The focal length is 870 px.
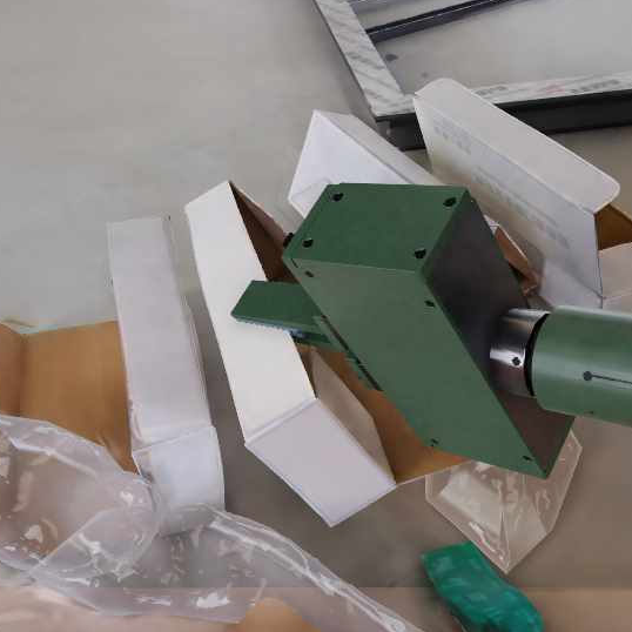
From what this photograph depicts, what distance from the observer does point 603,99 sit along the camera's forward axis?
0.898 metres

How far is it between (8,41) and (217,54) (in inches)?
11.73

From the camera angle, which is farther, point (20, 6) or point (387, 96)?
point (20, 6)

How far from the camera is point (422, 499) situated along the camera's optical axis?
0.554 metres

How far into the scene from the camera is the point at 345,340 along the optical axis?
15.51 inches

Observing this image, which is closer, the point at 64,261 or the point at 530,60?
the point at 64,261

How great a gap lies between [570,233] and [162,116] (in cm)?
53.5

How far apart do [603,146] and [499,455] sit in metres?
0.589

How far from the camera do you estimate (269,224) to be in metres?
0.573

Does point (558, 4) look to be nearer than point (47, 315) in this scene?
No

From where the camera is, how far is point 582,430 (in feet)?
1.961

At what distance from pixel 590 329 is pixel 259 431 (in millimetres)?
161

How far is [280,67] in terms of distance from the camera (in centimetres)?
108.8

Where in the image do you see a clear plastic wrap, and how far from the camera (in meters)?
(73, 509), 0.504 meters

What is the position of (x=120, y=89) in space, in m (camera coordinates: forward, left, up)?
(1.050, 0.236, 0.273)

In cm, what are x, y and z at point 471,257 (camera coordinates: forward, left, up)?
(33.6, -6.0, 2.2)

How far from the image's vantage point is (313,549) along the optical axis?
0.526 metres

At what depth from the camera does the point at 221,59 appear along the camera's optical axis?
1113mm
